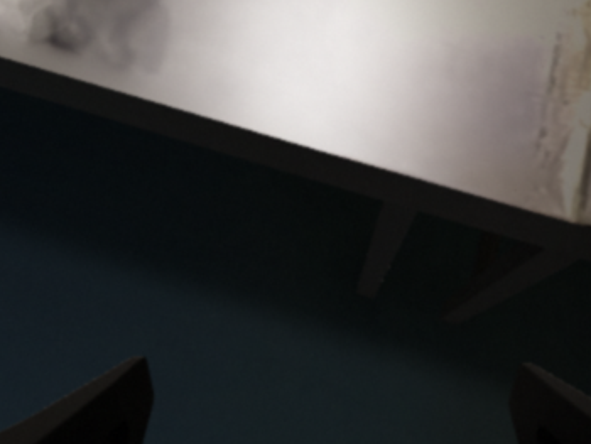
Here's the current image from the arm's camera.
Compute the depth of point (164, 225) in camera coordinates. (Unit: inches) 40.8 in
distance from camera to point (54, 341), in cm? 95.8 cm
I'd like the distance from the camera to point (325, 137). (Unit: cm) 26.3 cm
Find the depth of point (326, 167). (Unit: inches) 10.9 in
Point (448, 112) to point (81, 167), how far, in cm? 101.4 cm
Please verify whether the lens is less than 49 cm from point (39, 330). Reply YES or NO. NO
